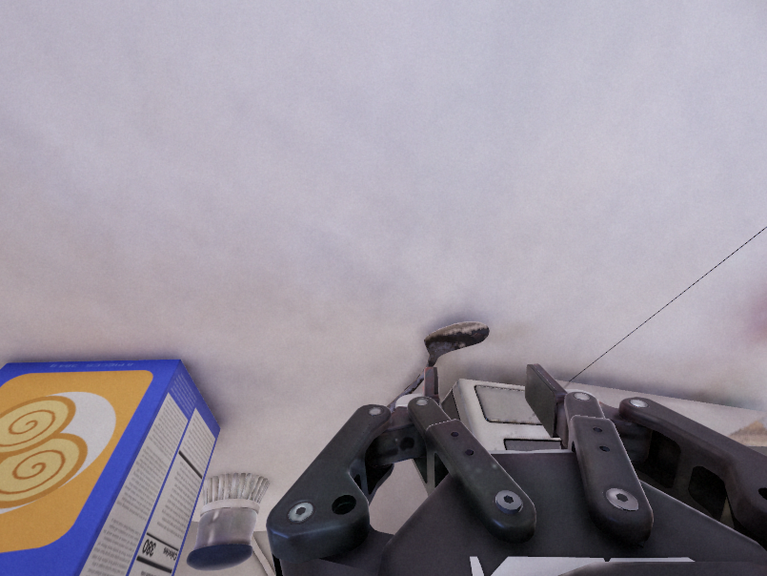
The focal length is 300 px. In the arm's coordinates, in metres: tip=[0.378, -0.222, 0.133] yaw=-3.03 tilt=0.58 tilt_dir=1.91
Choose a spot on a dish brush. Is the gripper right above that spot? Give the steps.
Dish brush: pixel (235, 517)
Going straight down, the gripper lands at: (460, 328)
Error right in the image ~ -0.230 m
Error up in the image ~ -0.200 m
Image right, in the arm's axes = (cos(yaw), sin(yaw)) = (cos(-3.03), sin(-3.03)) = (-0.994, -0.111)
Image up, in the arm's axes = (-sin(yaw), cos(yaw)) = (0.111, -0.994)
Move = error right * image right + error up * image up = -0.230 * (-0.994, -0.111) + (-0.200) * (0.111, -0.994) = (0.206, 0.224) m
Target = tip + move = (0.378, -0.222) + (0.206, 0.224) = (0.584, 0.002) m
Distance to move = sqrt(0.206**2 + 0.224**2) = 0.304 m
Lined up (within 0.02 m)? 0.304 >= 0.02, so no
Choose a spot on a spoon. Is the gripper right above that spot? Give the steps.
Spoon: pixel (446, 340)
Going straight down, the gripper lands at: (460, 328)
Error right in the image ~ -0.007 m
Error up in the image ~ -0.020 m
Image right, in the arm's axes = (cos(yaw), sin(yaw)) = (cos(-3.03), sin(-3.03)) = (-0.994, -0.111)
Image up, in the arm's axes = (-sin(yaw), cos(yaw)) = (0.111, -0.994)
Move = error right * image right + error up * image up = -0.007 * (-0.994, -0.111) + (-0.020) * (0.111, -0.994) = (0.005, 0.021) m
Target = tip + move = (0.378, -0.222) + (0.005, 0.021) = (0.383, -0.201) m
Distance to move = sqrt(0.005**2 + 0.021**2) = 0.022 m
Lined up (within 0.02 m)? 0.022 >= 0.02, so no
